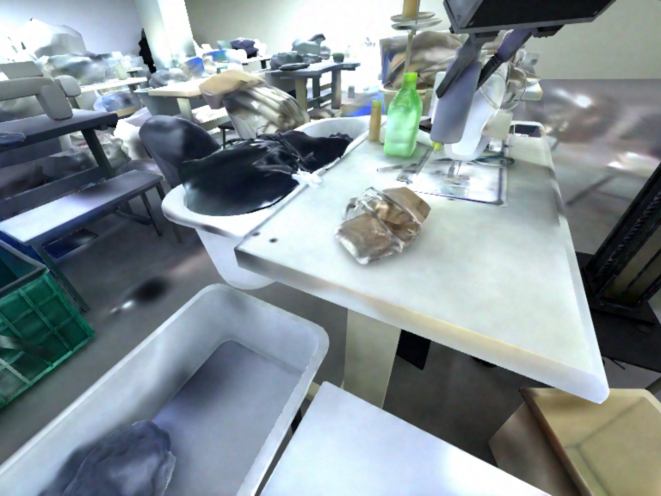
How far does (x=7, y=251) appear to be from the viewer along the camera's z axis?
1.024m

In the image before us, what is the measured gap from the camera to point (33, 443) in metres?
0.419

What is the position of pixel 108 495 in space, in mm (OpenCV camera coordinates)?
(-391, 431, 444)

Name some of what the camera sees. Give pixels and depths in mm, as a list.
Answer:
- purple-grey cylinder [450,123]: 427 mm
- green plastic bottle [410,119]: 781 mm

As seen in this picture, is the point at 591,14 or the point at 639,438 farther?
the point at 639,438

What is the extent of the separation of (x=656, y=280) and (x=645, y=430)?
40.7 cm

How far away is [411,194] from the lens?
52.6 cm

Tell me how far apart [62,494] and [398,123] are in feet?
3.568

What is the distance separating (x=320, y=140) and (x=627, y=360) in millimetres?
1030

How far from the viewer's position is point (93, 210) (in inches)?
48.10

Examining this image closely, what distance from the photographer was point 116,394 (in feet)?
1.750

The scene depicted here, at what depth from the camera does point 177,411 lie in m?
0.627

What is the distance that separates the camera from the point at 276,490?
1.415 ft

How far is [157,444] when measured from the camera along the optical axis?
51.5cm

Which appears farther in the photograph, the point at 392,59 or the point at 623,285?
the point at 392,59

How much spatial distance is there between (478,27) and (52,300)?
1.499m

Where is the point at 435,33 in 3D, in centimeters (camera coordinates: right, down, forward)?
(60.3, -129.9, 180.9)

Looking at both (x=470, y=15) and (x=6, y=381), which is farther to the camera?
(x=6, y=381)
